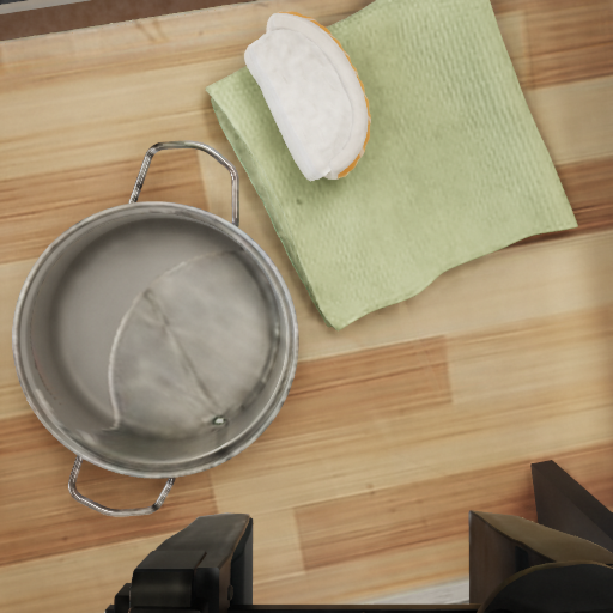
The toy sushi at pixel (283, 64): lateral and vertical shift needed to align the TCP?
left 21 millimeters, up 146 millimeters
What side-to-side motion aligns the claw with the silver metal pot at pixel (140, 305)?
left 78 millimeters
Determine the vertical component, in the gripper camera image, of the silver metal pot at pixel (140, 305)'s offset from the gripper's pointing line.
up 69 millimeters
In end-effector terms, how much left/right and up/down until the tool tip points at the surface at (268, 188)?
left 28 millimeters, up 113 millimeters
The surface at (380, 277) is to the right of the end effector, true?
yes
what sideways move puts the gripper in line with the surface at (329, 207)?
left 5 millimeters
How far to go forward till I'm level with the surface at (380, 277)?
87 millimeters
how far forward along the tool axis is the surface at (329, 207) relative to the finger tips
79 millimeters
